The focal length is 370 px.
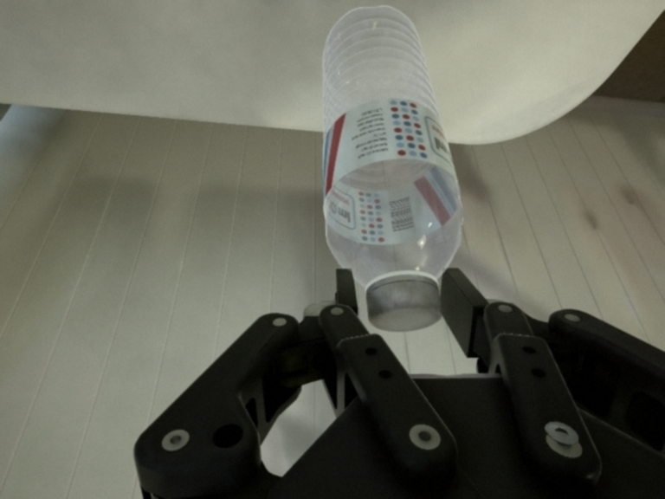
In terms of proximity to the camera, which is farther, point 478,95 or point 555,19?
point 478,95

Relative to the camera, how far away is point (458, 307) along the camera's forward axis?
0.145m

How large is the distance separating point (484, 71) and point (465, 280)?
0.625 ft

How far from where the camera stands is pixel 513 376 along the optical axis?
8.5 centimetres

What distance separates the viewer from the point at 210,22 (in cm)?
23.5

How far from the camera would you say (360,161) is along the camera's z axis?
156 mm

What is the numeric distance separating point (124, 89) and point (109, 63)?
20 mm

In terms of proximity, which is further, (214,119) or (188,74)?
(214,119)

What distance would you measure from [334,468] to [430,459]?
18mm

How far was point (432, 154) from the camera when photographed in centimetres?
15.7

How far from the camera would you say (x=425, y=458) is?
64 millimetres

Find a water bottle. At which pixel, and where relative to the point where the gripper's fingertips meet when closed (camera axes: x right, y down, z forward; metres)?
(385, 223), offset (-0.008, -0.027, -0.026)

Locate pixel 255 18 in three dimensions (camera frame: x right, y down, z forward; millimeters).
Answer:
(-48, -144, 234)

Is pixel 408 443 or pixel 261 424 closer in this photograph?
pixel 408 443

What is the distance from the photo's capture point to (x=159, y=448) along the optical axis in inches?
2.83

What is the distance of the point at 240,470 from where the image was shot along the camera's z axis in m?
0.071

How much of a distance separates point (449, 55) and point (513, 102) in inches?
2.83

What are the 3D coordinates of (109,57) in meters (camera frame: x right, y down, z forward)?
(-0.151, -0.130, 0.253)
